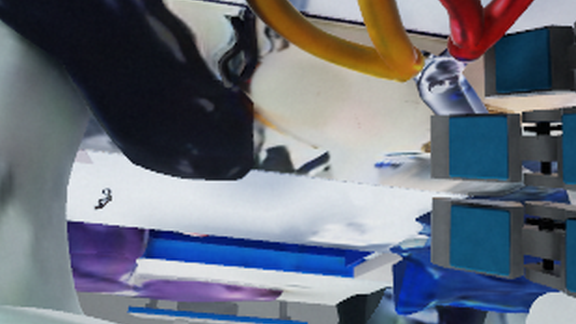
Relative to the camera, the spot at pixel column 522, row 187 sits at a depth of 13 inches.
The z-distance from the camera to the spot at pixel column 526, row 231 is 6 inches.
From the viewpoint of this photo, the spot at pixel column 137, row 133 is 10 inches away.
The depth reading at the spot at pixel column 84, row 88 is 8 inches.
